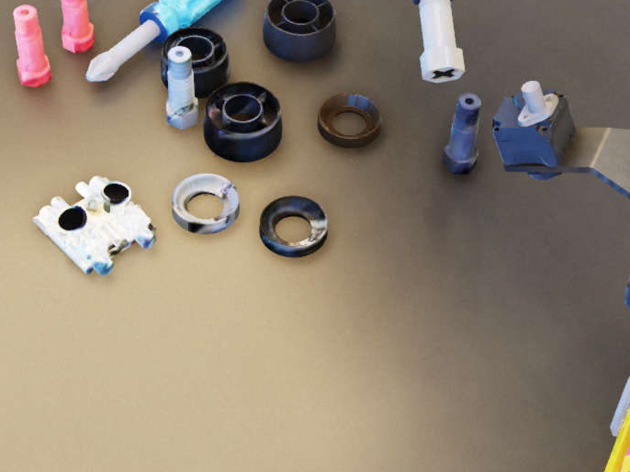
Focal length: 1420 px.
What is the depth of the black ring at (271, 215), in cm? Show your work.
Real size ~ 3.8 cm
Opposite edges: (259, 226), (327, 226)
Apparent size = 327 - 259 = 68 px
Depth = focal length * real size / apparent size = 1420 * 3.8 / 68 = 79.4 cm
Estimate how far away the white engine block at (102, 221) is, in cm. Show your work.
Real size ~ 4.7 cm
Opposite edges: (61, 248), (132, 202)
Apparent size = sqrt((132 - 61)**2 + (248 - 202)**2) = 85 px
Depth = focal length * real size / apparent size = 1420 * 4.7 / 85 = 78.5 cm
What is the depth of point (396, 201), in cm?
82.5
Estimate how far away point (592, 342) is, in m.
0.766
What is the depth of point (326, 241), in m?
0.802
